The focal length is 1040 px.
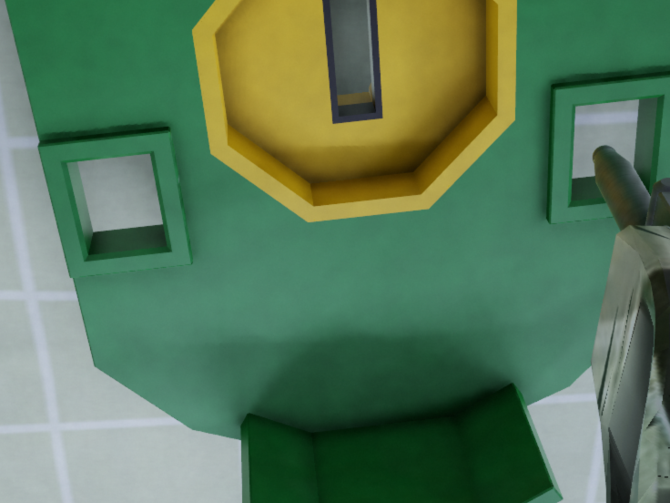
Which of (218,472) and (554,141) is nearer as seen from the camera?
(554,141)

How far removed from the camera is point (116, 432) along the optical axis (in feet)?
0.859

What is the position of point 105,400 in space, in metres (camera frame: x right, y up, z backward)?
(-0.057, -0.037, -0.257)

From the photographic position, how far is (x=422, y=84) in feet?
0.601

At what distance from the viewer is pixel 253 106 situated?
182 mm

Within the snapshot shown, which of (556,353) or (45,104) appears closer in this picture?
(45,104)

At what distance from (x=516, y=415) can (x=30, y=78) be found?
0.108 meters

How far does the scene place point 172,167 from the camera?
17.5 cm

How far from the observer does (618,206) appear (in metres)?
0.141

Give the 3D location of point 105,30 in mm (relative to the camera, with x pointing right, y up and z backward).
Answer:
(-36, 35, -164)

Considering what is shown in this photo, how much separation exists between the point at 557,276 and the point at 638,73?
1.59 inches

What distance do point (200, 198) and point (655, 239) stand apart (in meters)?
0.089

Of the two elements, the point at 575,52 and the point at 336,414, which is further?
the point at 336,414

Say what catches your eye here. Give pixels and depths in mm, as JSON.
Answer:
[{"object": "dark grey peg", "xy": [622, 187], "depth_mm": 143}]

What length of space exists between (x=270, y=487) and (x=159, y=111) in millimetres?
70

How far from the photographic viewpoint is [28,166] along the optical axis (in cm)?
22.4

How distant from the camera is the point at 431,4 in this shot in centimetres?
17.6

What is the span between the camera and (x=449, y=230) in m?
0.188
